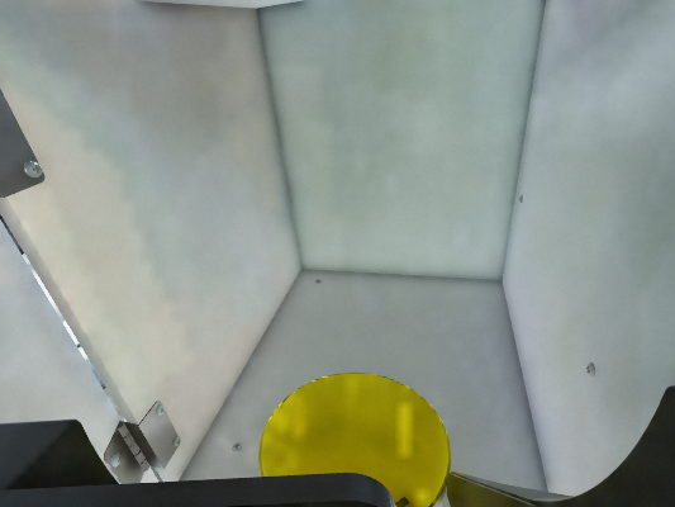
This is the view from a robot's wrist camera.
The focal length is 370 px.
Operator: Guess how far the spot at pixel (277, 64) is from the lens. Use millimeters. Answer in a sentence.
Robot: The depth of the spot at pixel (277, 64) is 354 mm.
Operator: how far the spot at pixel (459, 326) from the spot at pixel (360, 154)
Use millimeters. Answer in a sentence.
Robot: The vector from the spot at pixel (459, 326) to the spot at pixel (360, 154) has a length of 197 mm.
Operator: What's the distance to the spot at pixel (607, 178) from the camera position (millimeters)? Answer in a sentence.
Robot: The image puts the spot at pixel (607, 178) at a depth of 171 mm.
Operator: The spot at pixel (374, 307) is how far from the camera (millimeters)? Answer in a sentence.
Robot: The camera is separated from the spot at pixel (374, 307) by 397 mm.
